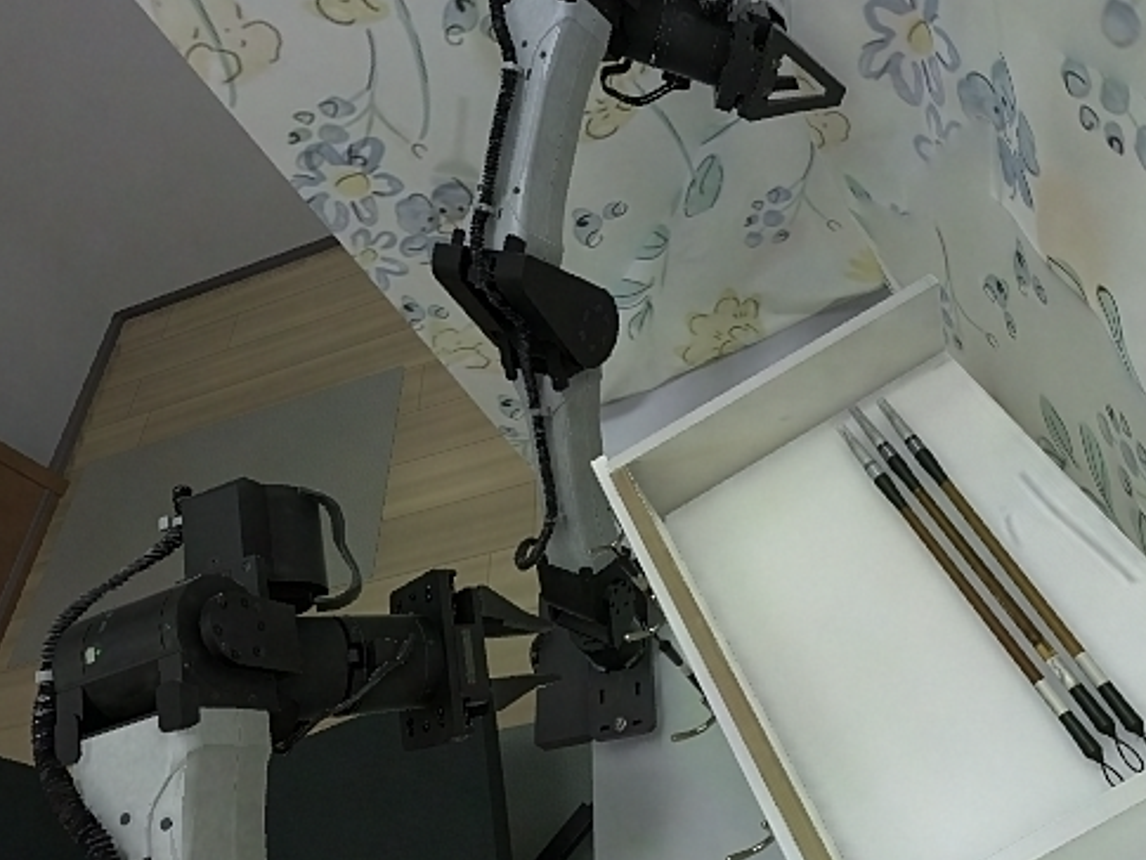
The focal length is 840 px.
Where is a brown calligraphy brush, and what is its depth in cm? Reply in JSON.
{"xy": [988, 617], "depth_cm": 47.5}
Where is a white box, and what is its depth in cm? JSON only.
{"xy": [797, 624], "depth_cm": 51.8}
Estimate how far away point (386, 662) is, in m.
0.462
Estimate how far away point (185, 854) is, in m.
0.333
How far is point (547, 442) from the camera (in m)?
0.703
